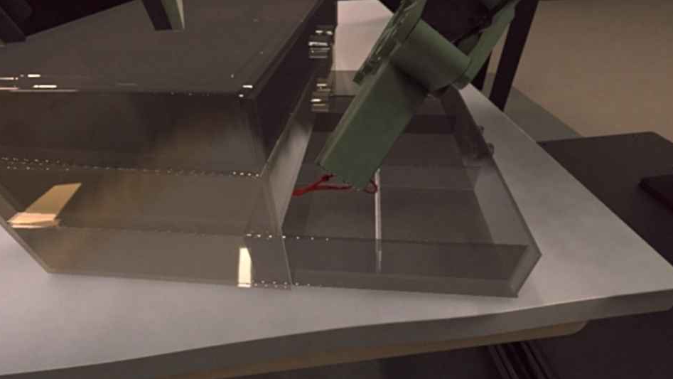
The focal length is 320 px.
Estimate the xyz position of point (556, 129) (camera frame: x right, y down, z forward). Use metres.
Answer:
(1.057, -0.289, 1.556)

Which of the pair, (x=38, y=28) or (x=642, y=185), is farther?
(x=38, y=28)

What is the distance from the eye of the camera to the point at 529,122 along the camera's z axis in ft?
5.290

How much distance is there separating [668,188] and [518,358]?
446mm

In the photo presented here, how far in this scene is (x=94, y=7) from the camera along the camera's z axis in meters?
1.265

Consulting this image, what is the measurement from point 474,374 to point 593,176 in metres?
0.493

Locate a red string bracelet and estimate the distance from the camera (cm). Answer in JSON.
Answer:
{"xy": [324, 178], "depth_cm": 15.4}

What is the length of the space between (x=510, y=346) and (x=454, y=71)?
536mm

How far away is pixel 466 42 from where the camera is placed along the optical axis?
0.137 meters

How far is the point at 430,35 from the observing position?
114 mm

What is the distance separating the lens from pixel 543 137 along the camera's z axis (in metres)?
1.499

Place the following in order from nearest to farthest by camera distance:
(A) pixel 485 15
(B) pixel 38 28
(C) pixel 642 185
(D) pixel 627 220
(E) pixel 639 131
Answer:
(A) pixel 485 15 < (D) pixel 627 220 < (C) pixel 642 185 < (B) pixel 38 28 < (E) pixel 639 131

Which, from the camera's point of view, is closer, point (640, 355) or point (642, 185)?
point (640, 355)

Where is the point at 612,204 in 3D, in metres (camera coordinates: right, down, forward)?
(0.511, 0.028, 0.598)

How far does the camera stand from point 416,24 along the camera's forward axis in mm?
115

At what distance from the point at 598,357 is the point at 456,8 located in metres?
0.464

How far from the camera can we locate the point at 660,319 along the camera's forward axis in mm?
425

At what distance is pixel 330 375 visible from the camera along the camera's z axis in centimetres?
72.9
